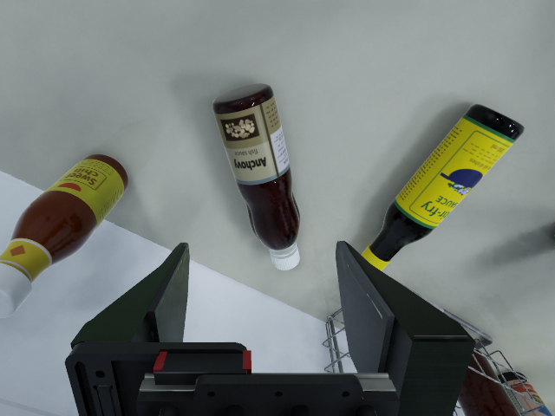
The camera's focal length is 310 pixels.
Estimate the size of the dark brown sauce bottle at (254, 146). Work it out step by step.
True span ≈ 16.3 cm
Endpoints: (239, 87), (281, 253)
Span in pixels = sqrt((281 - 239)^2 + (253 - 87)^2) = 171 px
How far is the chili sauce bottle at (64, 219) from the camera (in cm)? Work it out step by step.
True span ≈ 5.0 cm
Endpoints: (39, 195), (86, 241)
Span in pixels = sqrt((86 - 39)^2 + (241 - 195)^2) = 66 px
Distance = focal length * true span / span in pixels = 310 * 5.0 / 66 = 23.5 cm
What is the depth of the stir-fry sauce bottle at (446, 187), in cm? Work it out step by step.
True span ≈ 4.5 cm
Endpoints: (421, 166), (461, 200)
Span in pixels = sqrt((461 - 421)^2 + (200 - 166)^2) = 52 px
Distance = focal length * true span / span in pixels = 310 * 4.5 / 52 = 26.8 cm
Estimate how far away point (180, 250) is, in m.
0.17
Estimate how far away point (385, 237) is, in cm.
32.1
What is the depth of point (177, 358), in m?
0.10
